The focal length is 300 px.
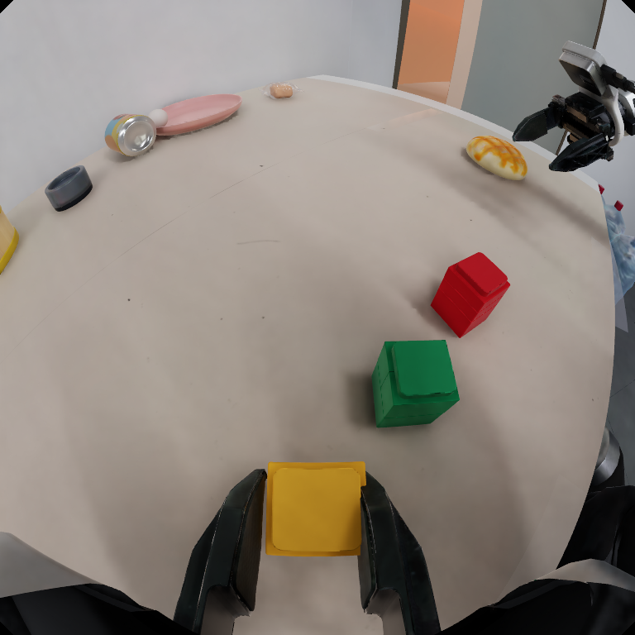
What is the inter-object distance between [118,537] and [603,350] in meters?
0.373

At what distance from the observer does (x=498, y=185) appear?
1.041ft

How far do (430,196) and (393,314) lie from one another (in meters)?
0.167

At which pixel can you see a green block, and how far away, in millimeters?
[409,398], 122 millimeters

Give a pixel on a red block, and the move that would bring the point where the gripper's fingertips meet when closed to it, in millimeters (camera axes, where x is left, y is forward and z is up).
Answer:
[468, 287], offset (-88, 59, 72)

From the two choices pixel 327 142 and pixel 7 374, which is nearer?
pixel 7 374

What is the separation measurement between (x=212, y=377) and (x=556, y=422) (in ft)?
0.733

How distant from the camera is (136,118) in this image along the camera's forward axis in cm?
31.7

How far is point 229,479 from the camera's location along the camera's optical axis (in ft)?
0.443

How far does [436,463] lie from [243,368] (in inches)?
4.77

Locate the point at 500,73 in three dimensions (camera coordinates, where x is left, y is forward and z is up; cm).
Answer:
(-83.0, 87.4, 110.7)

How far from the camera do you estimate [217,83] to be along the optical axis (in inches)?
20.26

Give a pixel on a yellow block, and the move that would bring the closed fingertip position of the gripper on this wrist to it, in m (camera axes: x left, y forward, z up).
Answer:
[318, 526], offset (-0.001, -0.027, -0.007)

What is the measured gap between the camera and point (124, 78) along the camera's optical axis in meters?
0.358

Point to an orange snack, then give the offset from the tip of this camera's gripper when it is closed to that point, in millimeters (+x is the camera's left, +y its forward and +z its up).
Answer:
[287,92], offset (61, 394, 512)

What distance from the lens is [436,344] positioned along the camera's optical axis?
0.438ft

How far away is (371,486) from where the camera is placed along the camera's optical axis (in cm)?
8.5

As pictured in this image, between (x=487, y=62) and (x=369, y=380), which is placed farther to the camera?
(x=487, y=62)

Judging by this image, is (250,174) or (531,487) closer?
(531,487)

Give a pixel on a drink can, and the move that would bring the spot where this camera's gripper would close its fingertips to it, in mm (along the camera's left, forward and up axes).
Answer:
(140, 139), offset (266, 246, 324)

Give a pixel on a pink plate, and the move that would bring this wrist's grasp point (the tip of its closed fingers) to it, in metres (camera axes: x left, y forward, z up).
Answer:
[223,106], offset (0.184, 0.374, 0.470)

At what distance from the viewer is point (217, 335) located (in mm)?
185

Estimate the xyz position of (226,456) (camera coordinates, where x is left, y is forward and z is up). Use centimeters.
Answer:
(4.7, 14.2, -7.3)
